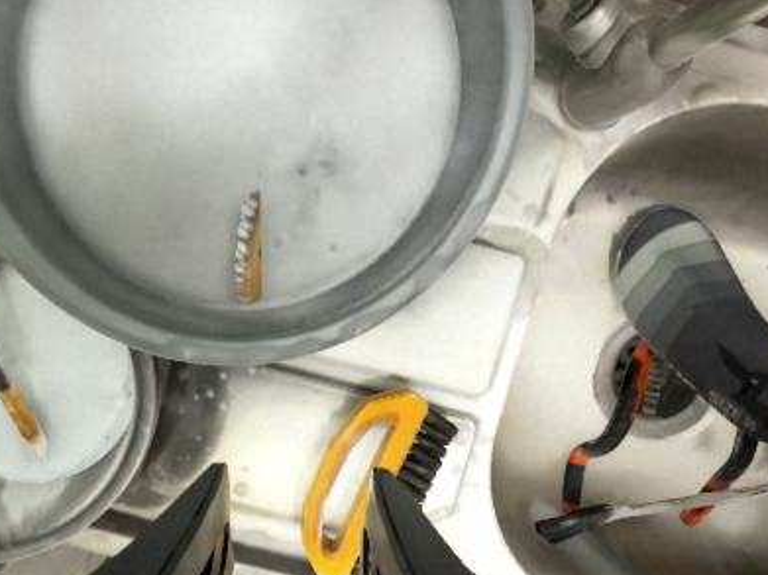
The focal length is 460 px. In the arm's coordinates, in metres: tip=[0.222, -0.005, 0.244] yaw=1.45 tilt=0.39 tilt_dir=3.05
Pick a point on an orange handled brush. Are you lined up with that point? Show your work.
Orange handled brush: pixel (395, 409)
Spot straight below the gripper: (308, 369)
Error right in the image ≈ 0.049 m
Error up in the image ≈ -0.017 m
Image right, in the arm's axes = (cos(yaw), sin(yaw)) = (cos(1.45), sin(1.45)) = (0.121, 0.993)
Image up, in the arm's axes = (-sin(yaw), cos(yaw)) = (-0.993, 0.121)
Move = error right · image right + error up · image up = 0.049 · (0.121, 0.993) + (-0.017) · (-0.993, 0.121) = (0.023, 0.047) m
Target = tip + move = (0.222, -0.005) + (0.023, 0.047) = (0.245, 0.042) m
Length of the move = √(0.023² + 0.047²) = 0.052 m
Lined up (within 0.02 m)? 0.052 ≥ 0.02, so no
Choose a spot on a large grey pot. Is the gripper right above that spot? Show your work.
Large grey pot: pixel (209, 63)
Spot straight below the gripper: (308, 369)
Error right in the image ≈ -0.046 m
Error up in the image ≈ 0.139 m
Image right, in the arm's axes = (cos(yaw), sin(yaw)) = (cos(1.45), sin(1.45)) = (0.121, 0.993)
Image up, in the arm's axes = (-sin(yaw), cos(yaw)) = (-0.993, 0.121)
Move = error right · image right + error up · image up = -0.046 · (0.121, 0.993) + 0.139 · (-0.993, 0.121) = (-0.144, -0.029) m
Target = tip + move = (0.222, -0.005) + (-0.144, -0.029) = (0.078, -0.034) m
Length of the move = √((-0.144)² + (-0.029)²) = 0.147 m
Lined up (within 0.02 m)? 0.147 ≥ 0.02, so no
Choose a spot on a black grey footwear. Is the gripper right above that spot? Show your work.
Black grey footwear: pixel (672, 297)
Spot straight below the gripper: (308, 369)
Error right in the image ≈ 0.289 m
Error up in the image ≈ 0.052 m
Image right, in the arm's axes = (cos(yaw), sin(yaw)) = (cos(1.45), sin(1.45)) = (0.121, 0.993)
Image up, in the arm's axes = (-sin(yaw), cos(yaw)) = (-0.993, 0.121)
Move = error right · image right + error up · image up = 0.289 · (0.121, 0.993) + 0.052 · (-0.993, 0.121) = (-0.017, 0.293) m
Target = tip + move = (0.222, -0.005) + (-0.017, 0.293) = (0.205, 0.288) m
Length of the move = √((-0.017)² + 0.293²) = 0.293 m
Lined up (within 0.02 m)? 0.293 ≥ 0.02, so no
